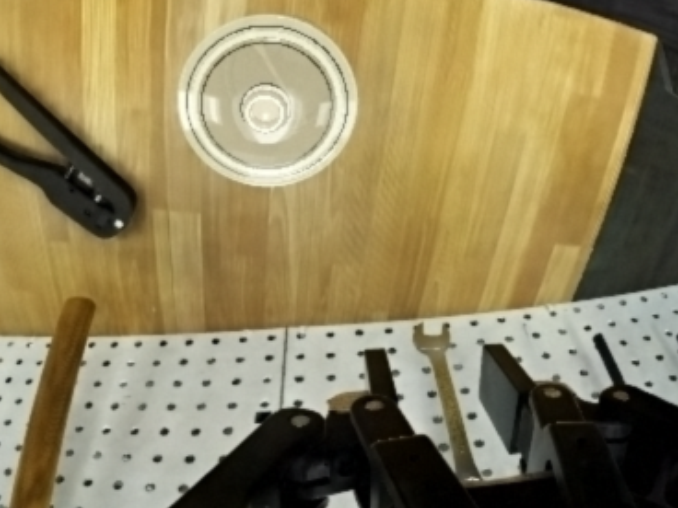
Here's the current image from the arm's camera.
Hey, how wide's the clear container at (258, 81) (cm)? 9.2 cm
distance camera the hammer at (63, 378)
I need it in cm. 30.6 cm
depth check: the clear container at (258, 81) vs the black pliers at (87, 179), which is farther the black pliers
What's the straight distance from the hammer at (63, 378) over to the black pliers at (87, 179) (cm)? 15.2 cm
